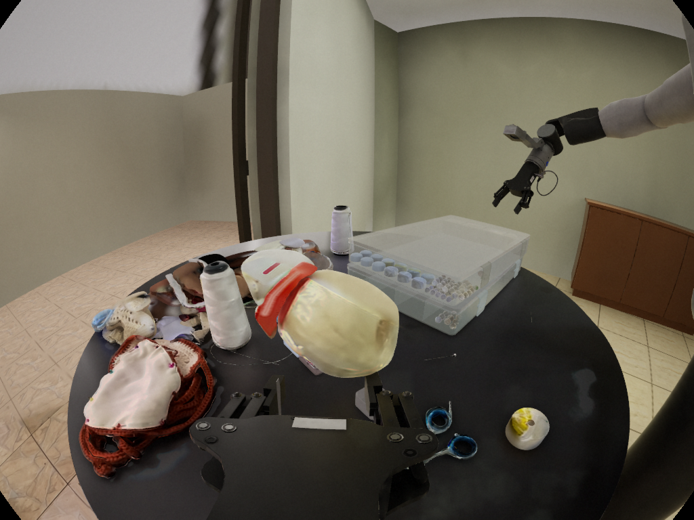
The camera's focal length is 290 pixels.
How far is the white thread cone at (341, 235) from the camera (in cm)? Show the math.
Actual size ≈ 11.5 cm
Endpoints: (341, 205), (341, 255)
Size in pixels = 255 − 205 = 50 px
Distance = focal length × actual size ÷ size in pixels = 290 × 11.5 ÷ 50 = 66.7 cm
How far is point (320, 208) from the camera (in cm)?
154.3
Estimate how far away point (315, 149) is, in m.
1.375
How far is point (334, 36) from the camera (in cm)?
138.9
